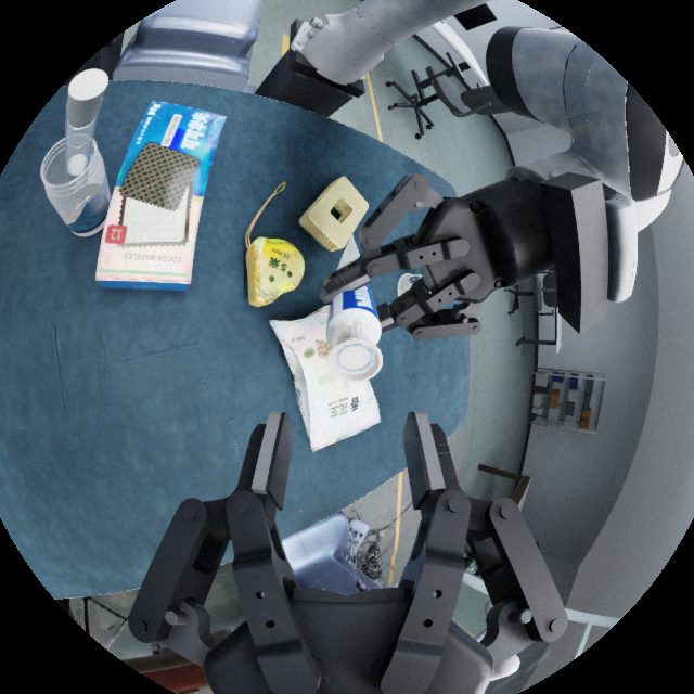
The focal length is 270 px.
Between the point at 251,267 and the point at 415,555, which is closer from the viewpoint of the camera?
the point at 415,555

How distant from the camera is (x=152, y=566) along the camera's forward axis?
0.154 feet

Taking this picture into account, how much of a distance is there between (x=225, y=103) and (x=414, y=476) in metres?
0.471

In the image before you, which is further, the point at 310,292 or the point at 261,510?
the point at 310,292

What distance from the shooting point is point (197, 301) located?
26.7cm

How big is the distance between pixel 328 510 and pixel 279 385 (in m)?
0.251

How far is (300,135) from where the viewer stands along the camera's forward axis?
327 millimetres

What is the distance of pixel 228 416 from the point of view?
0.297 meters

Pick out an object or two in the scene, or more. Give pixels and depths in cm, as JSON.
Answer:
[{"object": "yellow tape measure", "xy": [283, 266], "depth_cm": 29.3}]

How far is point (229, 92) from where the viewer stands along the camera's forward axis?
0.779 feet

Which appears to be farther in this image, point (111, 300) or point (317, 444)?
point (317, 444)

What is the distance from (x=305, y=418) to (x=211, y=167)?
1.190 feet

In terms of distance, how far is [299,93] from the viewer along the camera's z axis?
358mm

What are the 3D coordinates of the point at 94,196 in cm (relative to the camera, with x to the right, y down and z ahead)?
(-20.8, -12.4, 12.3)

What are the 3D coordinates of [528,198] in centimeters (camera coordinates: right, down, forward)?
(11.4, -9.3, 12.2)

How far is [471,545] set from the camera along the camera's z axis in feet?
0.244

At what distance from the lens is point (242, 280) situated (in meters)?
0.300

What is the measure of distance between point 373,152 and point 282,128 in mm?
204
